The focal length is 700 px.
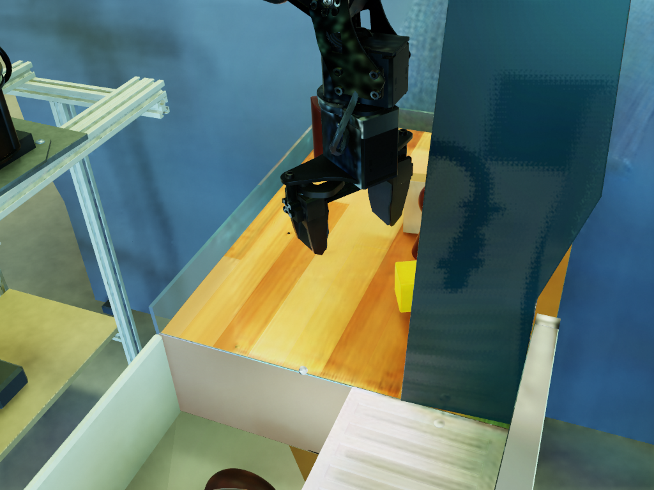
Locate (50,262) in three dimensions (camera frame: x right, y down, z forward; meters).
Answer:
(-0.610, 0.039, 1.534)

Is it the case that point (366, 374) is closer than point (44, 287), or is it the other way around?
point (366, 374)

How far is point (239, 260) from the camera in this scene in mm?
628

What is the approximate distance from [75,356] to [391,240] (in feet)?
2.061

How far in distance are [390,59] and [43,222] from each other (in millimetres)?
1459

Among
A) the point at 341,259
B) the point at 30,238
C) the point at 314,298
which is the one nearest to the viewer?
the point at 314,298

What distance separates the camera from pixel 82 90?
0.844 meters

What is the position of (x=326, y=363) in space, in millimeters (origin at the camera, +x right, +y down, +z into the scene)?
(0, 89, 522)

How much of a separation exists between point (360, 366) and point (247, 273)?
0.149 meters

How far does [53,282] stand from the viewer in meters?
1.478

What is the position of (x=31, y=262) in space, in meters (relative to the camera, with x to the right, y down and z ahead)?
(-0.652, 0.039, 1.537)

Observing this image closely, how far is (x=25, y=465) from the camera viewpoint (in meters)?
1.106

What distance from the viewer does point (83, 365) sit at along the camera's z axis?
3.429ft

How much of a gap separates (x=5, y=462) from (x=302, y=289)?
0.781m

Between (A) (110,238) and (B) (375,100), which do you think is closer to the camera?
(B) (375,100)

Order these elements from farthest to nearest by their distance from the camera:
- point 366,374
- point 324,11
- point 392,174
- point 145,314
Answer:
1. point 145,314
2. point 366,374
3. point 392,174
4. point 324,11

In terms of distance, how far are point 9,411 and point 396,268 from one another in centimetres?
69.6

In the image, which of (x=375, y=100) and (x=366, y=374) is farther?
(x=366, y=374)

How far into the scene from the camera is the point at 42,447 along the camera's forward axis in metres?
1.133

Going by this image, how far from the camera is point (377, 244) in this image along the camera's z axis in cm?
63.9

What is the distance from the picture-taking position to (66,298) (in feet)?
4.704

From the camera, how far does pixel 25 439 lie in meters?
1.147

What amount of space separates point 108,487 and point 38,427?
0.727 m
